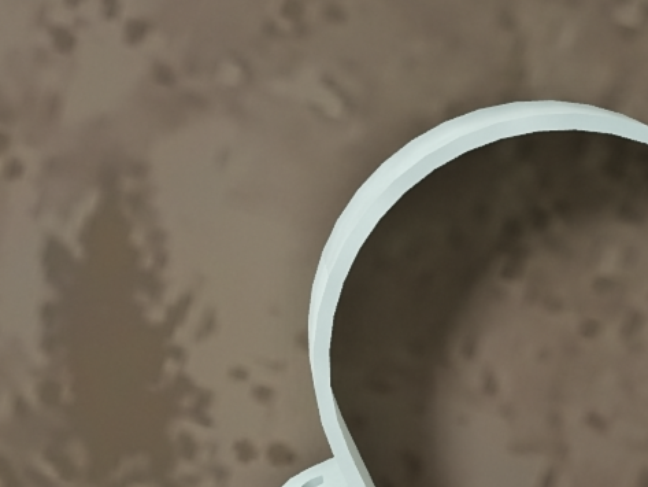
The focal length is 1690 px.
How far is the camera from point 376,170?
0.338 metres

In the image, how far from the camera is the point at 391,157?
0.338 metres

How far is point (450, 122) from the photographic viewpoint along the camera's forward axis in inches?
13.15

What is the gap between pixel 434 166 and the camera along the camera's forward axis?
1.030ft

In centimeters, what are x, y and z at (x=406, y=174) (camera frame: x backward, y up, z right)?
(-31.4, 1.3, 1.5)

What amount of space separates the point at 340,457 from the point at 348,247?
41 millimetres

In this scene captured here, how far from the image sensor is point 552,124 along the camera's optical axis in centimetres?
31.4

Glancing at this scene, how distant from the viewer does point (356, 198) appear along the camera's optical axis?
33.4 centimetres

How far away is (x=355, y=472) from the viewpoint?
1.062ft

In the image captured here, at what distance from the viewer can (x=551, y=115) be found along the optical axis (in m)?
0.313

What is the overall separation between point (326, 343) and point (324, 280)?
12 mm

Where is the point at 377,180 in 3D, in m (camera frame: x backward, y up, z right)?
(-0.329, 0.012, 0.010)

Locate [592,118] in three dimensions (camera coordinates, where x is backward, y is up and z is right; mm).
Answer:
(-314, 23, 49)

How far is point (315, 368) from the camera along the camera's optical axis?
1.049 ft
